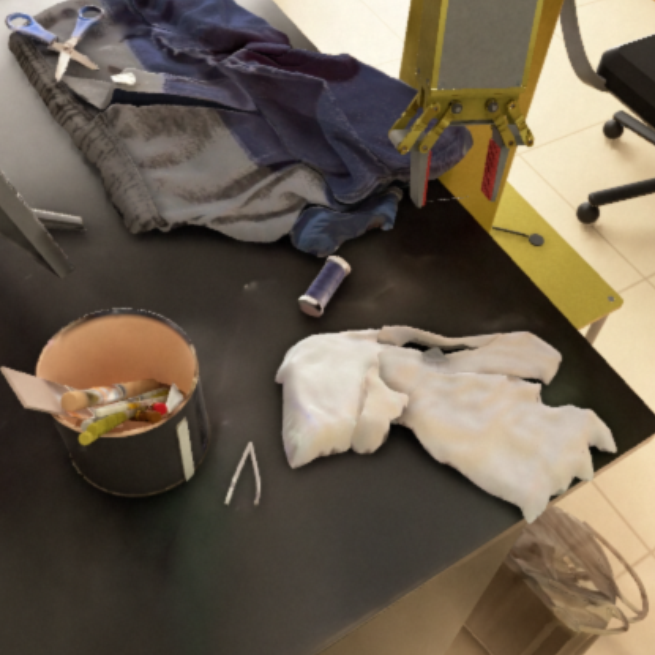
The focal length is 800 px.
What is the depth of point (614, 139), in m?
2.111
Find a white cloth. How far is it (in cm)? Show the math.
Location: (518, 452)
Opposite edges: (278, 369), (616, 448)
Size in pixels = sqrt((616 - 278)**2 + (448 - 369)**2) = 347 px
Physical size ~ 27.5 cm
Distance = focal length * physical size / size in pixels = 800 * 27.5 / 347 = 63.4 cm
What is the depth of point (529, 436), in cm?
62.2
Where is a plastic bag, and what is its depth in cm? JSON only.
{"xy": [562, 562], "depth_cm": 106.5}
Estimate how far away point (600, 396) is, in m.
0.672
